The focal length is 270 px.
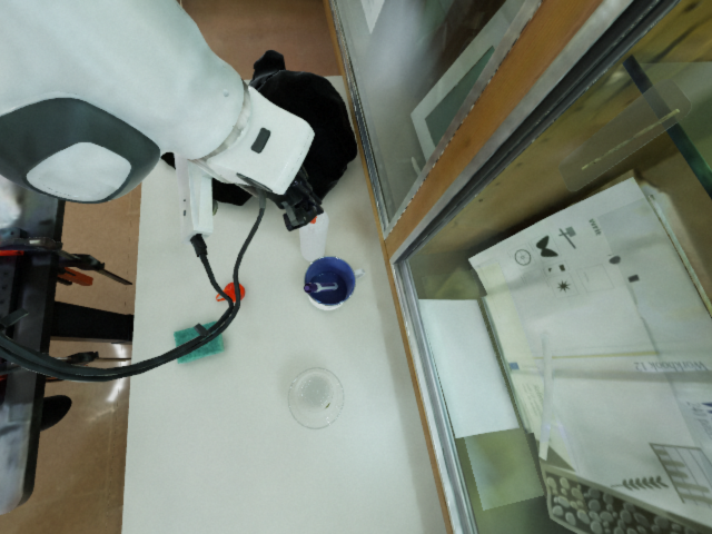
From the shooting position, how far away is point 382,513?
0.48m

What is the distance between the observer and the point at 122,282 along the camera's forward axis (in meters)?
0.59

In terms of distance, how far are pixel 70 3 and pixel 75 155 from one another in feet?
0.27

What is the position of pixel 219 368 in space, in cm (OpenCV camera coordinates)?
(-27.0, 19.7, 49.6)

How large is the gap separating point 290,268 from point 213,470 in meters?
0.39

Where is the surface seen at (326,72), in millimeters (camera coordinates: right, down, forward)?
(-229, -1347, 1848)

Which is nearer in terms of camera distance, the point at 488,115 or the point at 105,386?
the point at 488,115

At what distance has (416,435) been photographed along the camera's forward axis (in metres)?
0.53

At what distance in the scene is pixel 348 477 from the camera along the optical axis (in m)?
0.48

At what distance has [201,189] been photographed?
0.873 ft

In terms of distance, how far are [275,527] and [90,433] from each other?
3.739 feet

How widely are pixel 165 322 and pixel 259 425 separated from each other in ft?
0.90

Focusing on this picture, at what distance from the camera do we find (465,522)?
38.8 cm

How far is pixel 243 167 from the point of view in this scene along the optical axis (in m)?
0.22

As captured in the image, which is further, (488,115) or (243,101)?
(488,115)

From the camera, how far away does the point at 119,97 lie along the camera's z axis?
14.9 centimetres

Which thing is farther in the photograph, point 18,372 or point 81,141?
point 18,372

